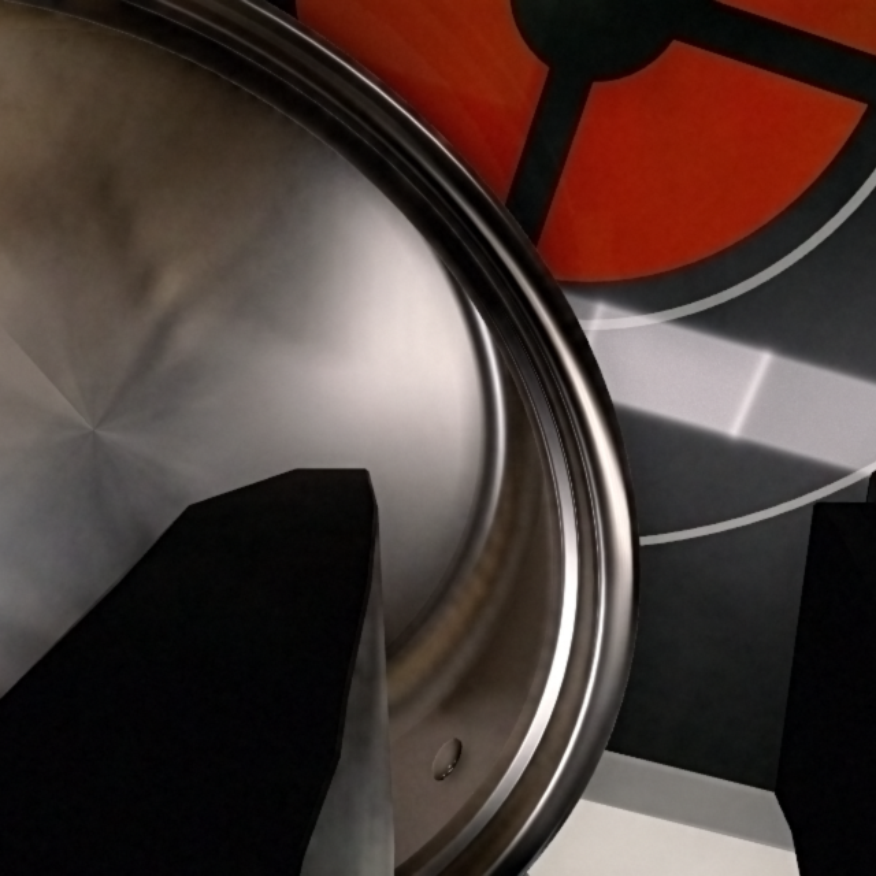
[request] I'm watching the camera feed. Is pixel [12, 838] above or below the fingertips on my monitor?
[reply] below
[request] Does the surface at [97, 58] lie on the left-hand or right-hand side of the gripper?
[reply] left
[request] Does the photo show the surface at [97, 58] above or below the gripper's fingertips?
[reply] above
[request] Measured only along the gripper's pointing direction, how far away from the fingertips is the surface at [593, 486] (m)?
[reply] approx. 0.009 m
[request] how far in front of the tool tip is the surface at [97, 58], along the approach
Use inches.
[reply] approx. 1.6 in
